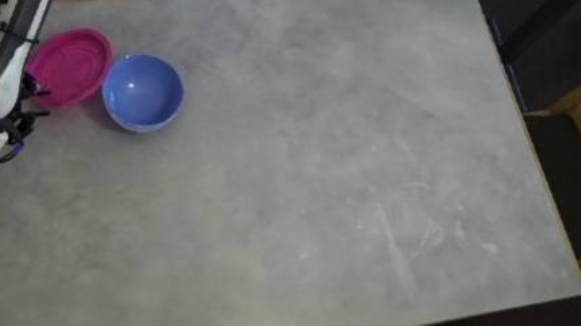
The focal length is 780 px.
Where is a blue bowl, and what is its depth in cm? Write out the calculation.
Position in the image: (139, 90)
Edges: (113, 63), (169, 119)
Size in the image = √((169 − 113)² + (119 − 63)²) = 79 px
True size ≈ 14.6 cm
Depth = focal length × true size / size in the image = 780 × 14.6 / 79 = 144.2 cm
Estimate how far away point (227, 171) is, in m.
1.470
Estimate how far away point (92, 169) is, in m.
1.425
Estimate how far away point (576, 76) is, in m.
2.662
